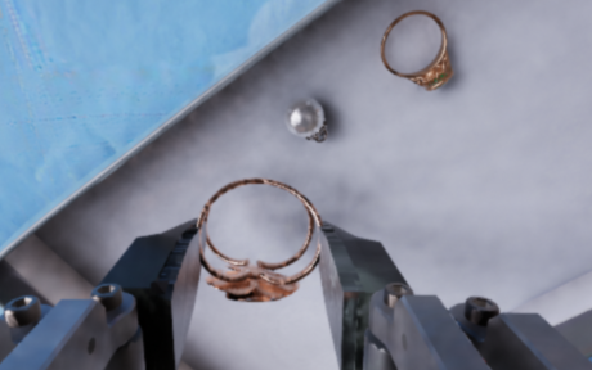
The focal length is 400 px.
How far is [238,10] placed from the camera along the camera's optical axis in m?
0.126

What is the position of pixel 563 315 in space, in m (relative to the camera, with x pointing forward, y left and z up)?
(0.189, -0.119, -0.058)

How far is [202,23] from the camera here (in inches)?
5.00

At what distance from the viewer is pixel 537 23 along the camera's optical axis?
136 millimetres

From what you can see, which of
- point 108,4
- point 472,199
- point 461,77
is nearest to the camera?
point 108,4

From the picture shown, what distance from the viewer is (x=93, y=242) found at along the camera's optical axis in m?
0.161

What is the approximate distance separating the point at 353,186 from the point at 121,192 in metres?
0.092

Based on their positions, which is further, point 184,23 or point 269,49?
point 184,23

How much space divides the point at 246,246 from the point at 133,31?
94 millimetres

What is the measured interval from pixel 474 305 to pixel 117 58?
126 mm

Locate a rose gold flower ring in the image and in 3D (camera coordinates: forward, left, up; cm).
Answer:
(263, 288), at (12.7, 1.1, -3.3)

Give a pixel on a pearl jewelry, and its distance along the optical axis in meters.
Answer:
(312, 117), 0.131 meters

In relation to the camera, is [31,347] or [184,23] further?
[184,23]

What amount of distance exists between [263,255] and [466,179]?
0.293ft

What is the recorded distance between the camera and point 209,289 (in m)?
0.180

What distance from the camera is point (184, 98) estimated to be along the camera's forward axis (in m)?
0.138

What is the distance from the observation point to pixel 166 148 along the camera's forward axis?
0.474 feet

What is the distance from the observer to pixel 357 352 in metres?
0.083

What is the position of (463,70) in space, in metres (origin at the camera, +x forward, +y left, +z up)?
(0.142, -0.059, 0.041)
